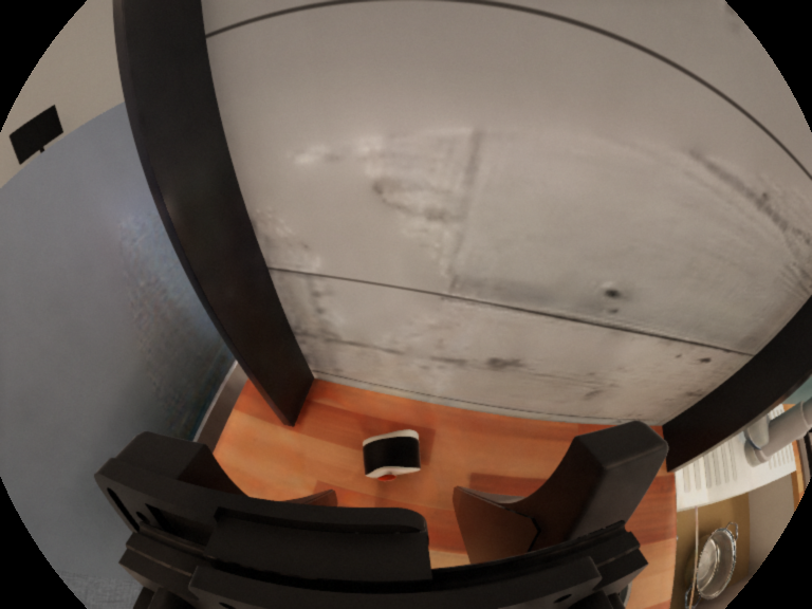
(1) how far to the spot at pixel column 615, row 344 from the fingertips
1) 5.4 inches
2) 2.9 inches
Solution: 1
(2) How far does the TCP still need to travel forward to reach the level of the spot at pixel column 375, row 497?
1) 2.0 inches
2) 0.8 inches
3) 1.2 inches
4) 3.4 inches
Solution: 3
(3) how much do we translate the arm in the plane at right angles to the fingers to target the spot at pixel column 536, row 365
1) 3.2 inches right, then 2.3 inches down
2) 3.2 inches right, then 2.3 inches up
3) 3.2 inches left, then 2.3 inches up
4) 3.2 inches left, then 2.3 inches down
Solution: 2
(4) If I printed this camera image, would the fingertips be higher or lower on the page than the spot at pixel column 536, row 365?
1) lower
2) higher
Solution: 1
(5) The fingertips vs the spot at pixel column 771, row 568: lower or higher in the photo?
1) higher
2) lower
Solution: 1
